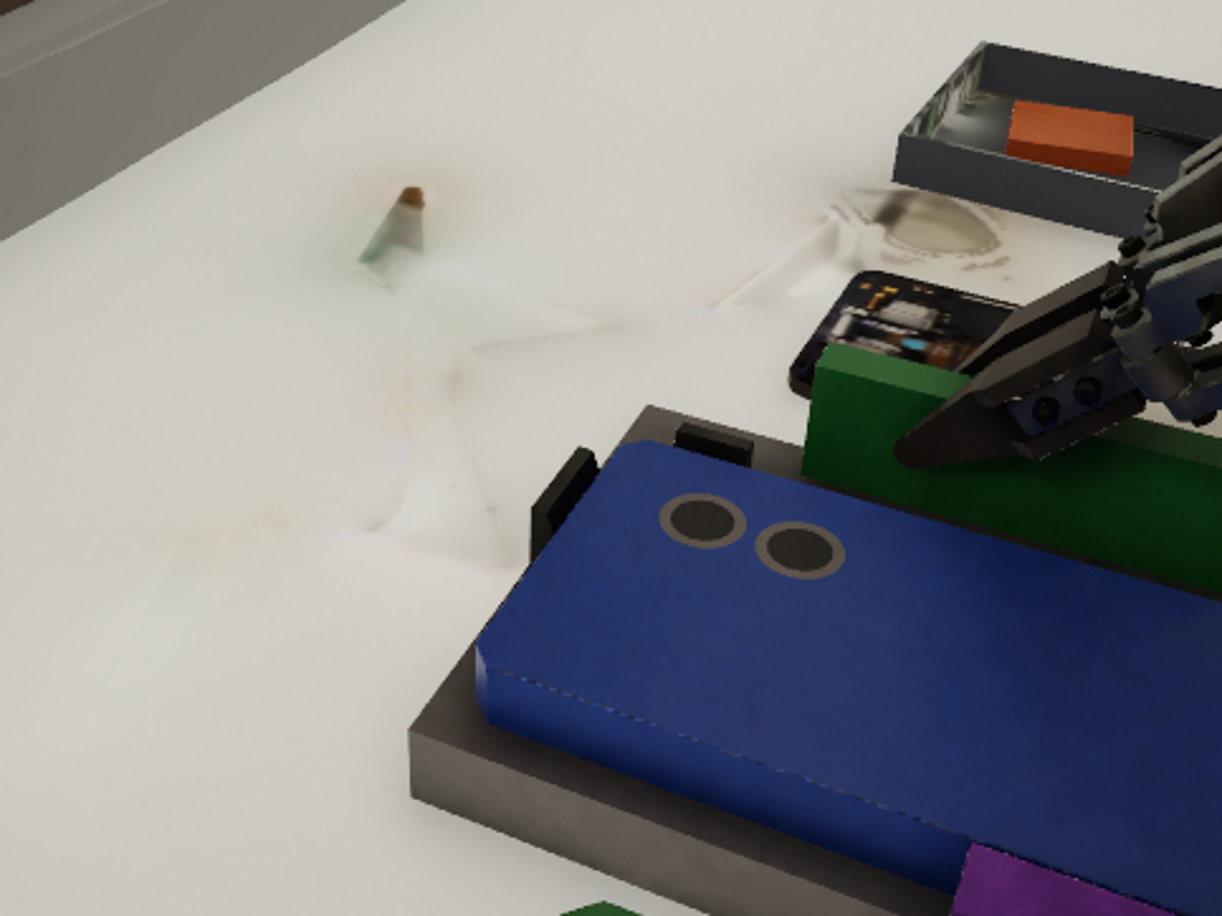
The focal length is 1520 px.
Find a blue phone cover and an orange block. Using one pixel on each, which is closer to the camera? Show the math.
Blue phone cover: pixel (846, 717), depth ≈ 28.4 cm
Orange block: pixel (1048, 132), depth ≈ 56.5 cm
Compare the depths: 28.4 < 56.5
Answer: blue phone cover
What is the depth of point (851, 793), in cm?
26.9
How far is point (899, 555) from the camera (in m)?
0.323
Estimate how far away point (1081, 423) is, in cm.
31.9
